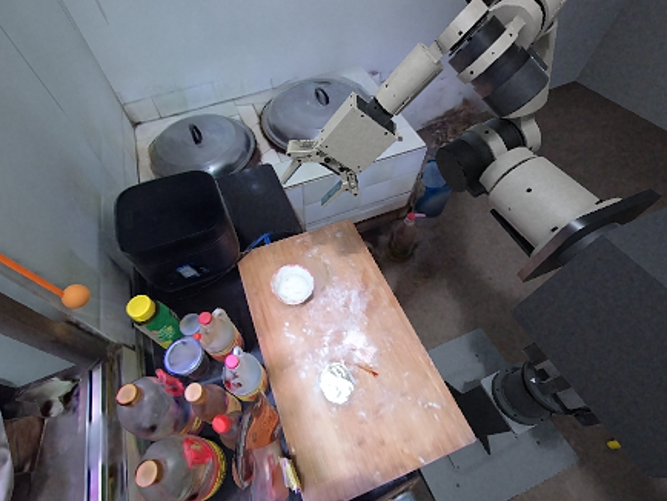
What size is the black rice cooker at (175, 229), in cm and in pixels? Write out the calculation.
Real size ≈ 28.4 cm
Edges: (118, 249), (228, 212)
Apparent size = √((228 - 118)² + (249 - 212)²) = 116 px
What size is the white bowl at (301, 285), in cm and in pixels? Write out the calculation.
Real size ≈ 11.4 cm
Edges: (278, 298), (307, 269)
Apparent size = √((307 - 278)² + (298 - 269)²) = 41 px
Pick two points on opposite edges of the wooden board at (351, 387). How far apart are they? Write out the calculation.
Real size ≈ 65.7 cm
Edges: (284, 239), (393, 479)
Apparent size = √((393 - 284)² + (479 - 239)²) = 264 px
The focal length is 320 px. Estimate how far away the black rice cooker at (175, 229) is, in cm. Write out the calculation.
Distance from the camera = focal length · real size / apparent size = 320 · 28.4 / 116 = 78.3 cm
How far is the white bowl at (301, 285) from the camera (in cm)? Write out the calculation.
Distance from the camera = focal length · real size / apparent size = 320 · 11.4 / 41 = 89.0 cm
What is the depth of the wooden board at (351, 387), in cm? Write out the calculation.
Distance from the camera = focal length · real size / apparent size = 320 · 65.7 / 264 = 79.6 cm
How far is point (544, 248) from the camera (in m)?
0.514
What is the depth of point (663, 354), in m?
0.405
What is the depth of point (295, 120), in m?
1.406
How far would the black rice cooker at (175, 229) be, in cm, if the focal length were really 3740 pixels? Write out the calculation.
Distance from the camera = focal length · real size / apparent size = 3740 · 28.4 / 116 = 915.7 cm
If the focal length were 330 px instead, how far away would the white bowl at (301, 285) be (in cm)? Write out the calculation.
Distance from the camera = focal length · real size / apparent size = 330 · 11.4 / 41 = 91.8 cm
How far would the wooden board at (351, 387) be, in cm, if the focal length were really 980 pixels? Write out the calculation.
Distance from the camera = focal length · real size / apparent size = 980 · 65.7 / 264 = 243.9 cm
